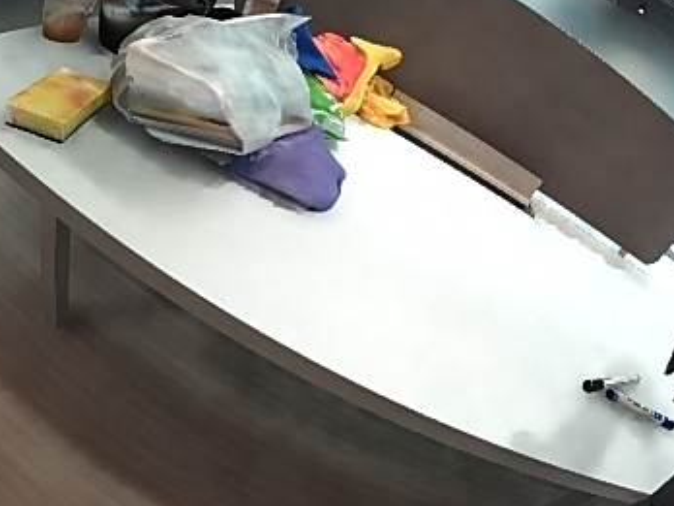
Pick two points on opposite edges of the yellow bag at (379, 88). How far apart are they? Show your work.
Actual span: about 14.6 cm
Endpoints: (373, 125), (387, 46)
Apparent span = sqrt((387 - 373)^2 + (125 - 46)^2) = 80 px
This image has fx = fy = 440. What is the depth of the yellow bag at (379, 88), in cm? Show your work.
Distance from the camera = focal length * actual span / apparent span = 440 * 14.6 / 80 = 80.3 cm
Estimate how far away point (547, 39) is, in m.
0.786
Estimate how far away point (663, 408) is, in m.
0.479
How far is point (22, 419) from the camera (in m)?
0.631
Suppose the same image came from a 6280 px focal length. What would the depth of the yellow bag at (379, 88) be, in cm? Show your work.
Distance from the camera = focal length * actual span / apparent span = 6280 * 14.6 / 80 = 1146.1 cm
